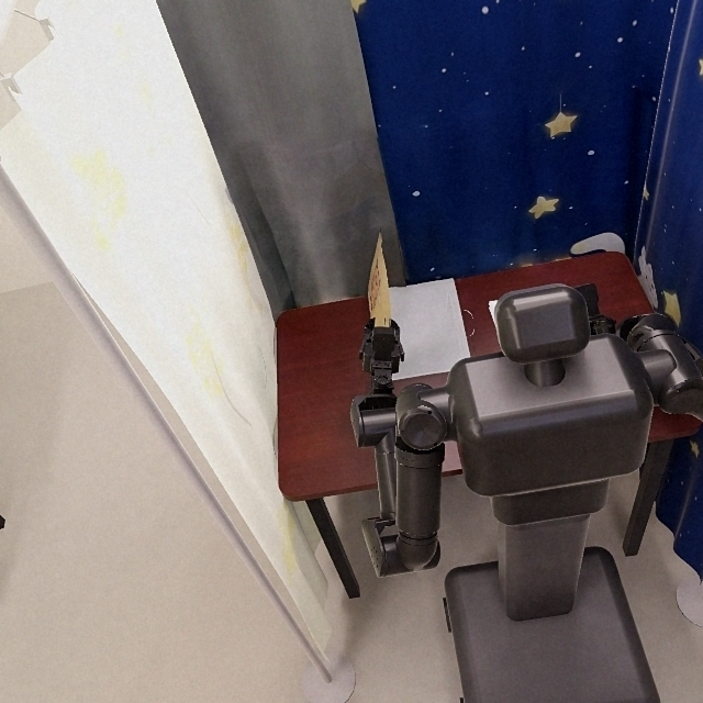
Prompt: The spot at (253, 582) closer than 1.7 metres to the lens?
Response: no

Prompt: Estimate how far from the lens the spot at (512, 447) is. Round it. Reply in plain English.
Response: The spot at (512, 447) lies at roughly 1.3 metres from the camera.

Prompt: How far back from the lens is the spot at (489, 346)? Round it. Reply in plain English.
Response: The distance between the lens and the spot at (489, 346) is 1.9 metres.

Prompt: State how much farther from the camera the spot at (138, 415) is than the spot at (544, 34). Round it. Reply in plain English.
Response: The spot at (138, 415) is farther from the camera than the spot at (544, 34) by 1.4 metres.

Prompt: Quick one: depth of the spot at (252, 679)? Round it. Reply in plain English.
Response: In this image, the depth of the spot at (252, 679) is roughly 2.3 metres.

